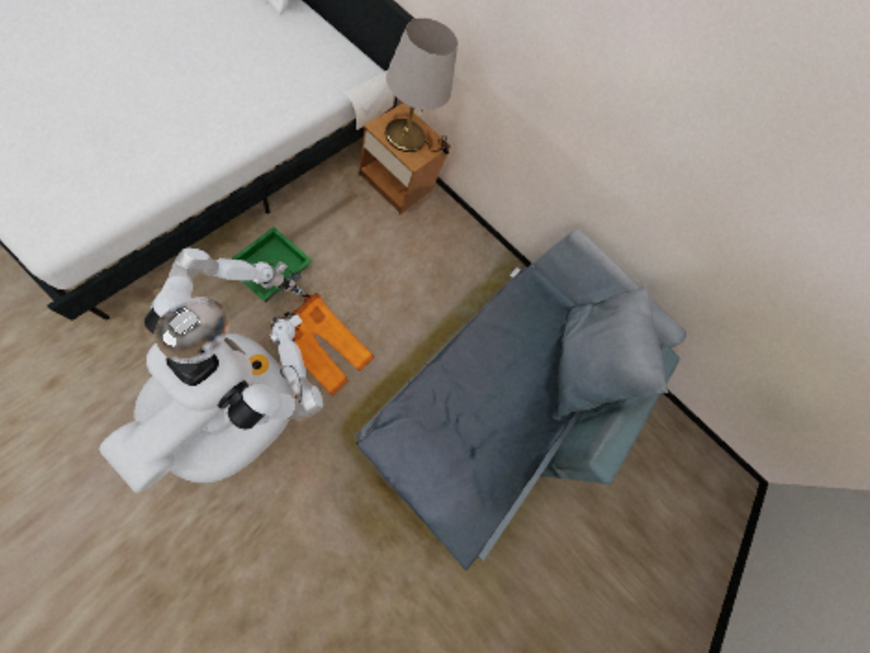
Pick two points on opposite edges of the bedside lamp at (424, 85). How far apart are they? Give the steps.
True span ≈ 31.9 cm
Opposite edges: (386, 80), (452, 90)
Span in the image = √((452 − 386)² + (90 − 80)²) = 67 px
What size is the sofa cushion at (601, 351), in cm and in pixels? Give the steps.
True span ≈ 45.7 cm
Opposite edges: (560, 361), (658, 338)
Span in the image = √((658 − 560)² + (361 − 338)²) = 101 px
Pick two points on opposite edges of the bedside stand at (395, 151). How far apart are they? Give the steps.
True span ≈ 57.7 cm
Opposite edges: (367, 122), (431, 187)
Span in the image = √((431 − 367)² + (187 − 122)²) = 91 px
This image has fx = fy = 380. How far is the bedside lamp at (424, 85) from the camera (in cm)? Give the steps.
Distance from the camera = focal length × true span ÷ span in the image = 380 × 31.9 ÷ 67 = 180.9 cm
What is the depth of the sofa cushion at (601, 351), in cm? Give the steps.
Distance from the camera = focal length × true span ÷ span in the image = 380 × 45.7 ÷ 101 = 171.9 cm
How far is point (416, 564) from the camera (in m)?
1.753
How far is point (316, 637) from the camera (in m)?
1.566
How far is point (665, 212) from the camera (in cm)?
174.0
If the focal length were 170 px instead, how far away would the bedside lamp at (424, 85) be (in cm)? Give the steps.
Distance from the camera = focal length × true span ÷ span in the image = 170 × 31.9 ÷ 67 = 80.9 cm
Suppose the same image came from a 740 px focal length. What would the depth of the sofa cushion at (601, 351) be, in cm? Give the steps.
Distance from the camera = focal length × true span ÷ span in the image = 740 × 45.7 ÷ 101 = 334.8 cm
